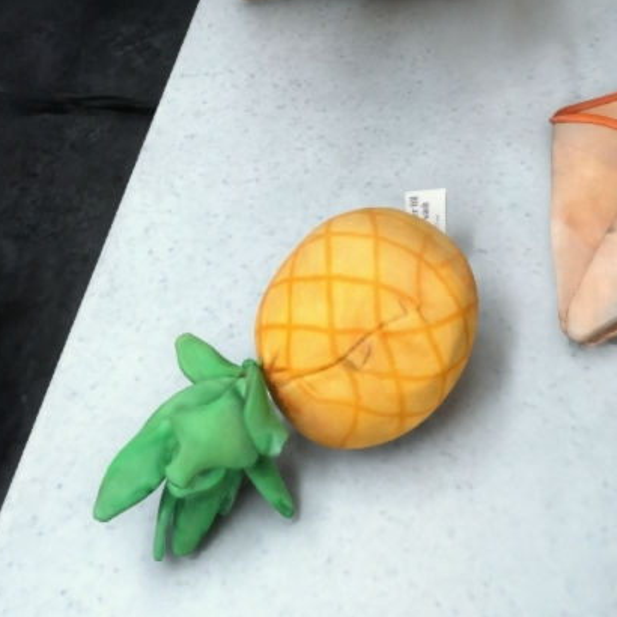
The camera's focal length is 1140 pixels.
Question: Seen from the camera, which is farther off, point (381, 6) or the stuffed pineapple near (386, 274)? Use a full sentence.
Answer: Measured from the camera, the farther of point (381, 6) and the stuffed pineapple near (386, 274) is point (381, 6).

Question: quick check: point (158, 358) or point (234, 423) closer to cam? Use a full sentence.
Answer: Of point (158, 358) and point (234, 423), nearest the camera position is point (234, 423).

Question: From where the camera stands, is point (485, 176) or point (378, 292) closer? Use a full sentence.
Answer: Out of point (485, 176) and point (378, 292), closest to the camera is point (378, 292).

Question: Along the viewing direction, how far away is point (15, 504), in cm? No need to be exact. Use a full sentence.
Answer: The camera sees point (15, 504) at a depth of 47 centimeters.

Question: I need the actual distance from point (158, 358) to the stuffed pineapple near (386, 274), not the on-screen one. I need it in cm. No need to be exact. Use a full sentence.
Answer: As the crow flies, point (158, 358) to the stuffed pineapple near (386, 274) is 13 centimeters.

